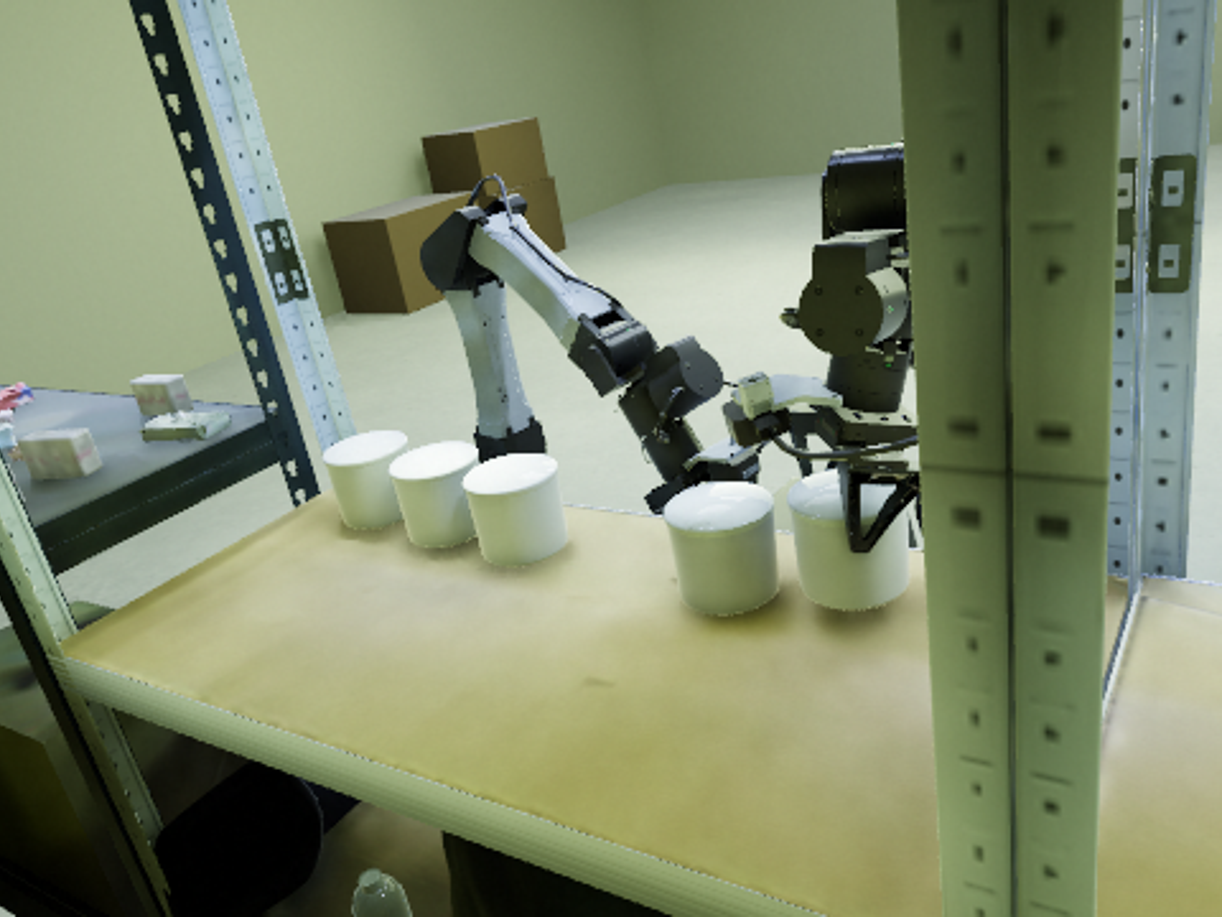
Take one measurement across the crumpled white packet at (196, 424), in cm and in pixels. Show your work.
Real span ~ 9.3 cm
Edges: (145, 427), (231, 423)
Span in pixels = sqrt((231 - 145)**2 + (427 - 423)**2) = 86 px
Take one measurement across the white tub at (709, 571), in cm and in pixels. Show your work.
Real span ~ 8.5 cm
Edges: (677, 574), (778, 559)
Span in pixels = sqrt((778 - 677)**2 + (574 - 559)**2) = 102 px
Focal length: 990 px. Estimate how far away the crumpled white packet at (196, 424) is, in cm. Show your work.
Depth = focal length * real span / span in pixels = 990 * 9.3 / 86 = 107.1 cm
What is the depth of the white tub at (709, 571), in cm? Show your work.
Depth = focal length * real span / span in pixels = 990 * 8.5 / 102 = 82.5 cm
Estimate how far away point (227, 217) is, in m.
1.076
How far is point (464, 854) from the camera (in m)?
0.807
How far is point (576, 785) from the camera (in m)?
0.653
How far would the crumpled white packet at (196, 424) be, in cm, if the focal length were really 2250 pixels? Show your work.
Depth = focal length * real span / span in pixels = 2250 * 9.3 / 86 = 243.3 cm
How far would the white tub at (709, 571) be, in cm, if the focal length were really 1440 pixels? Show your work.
Depth = focal length * real span / span in pixels = 1440 * 8.5 / 102 = 120.0 cm
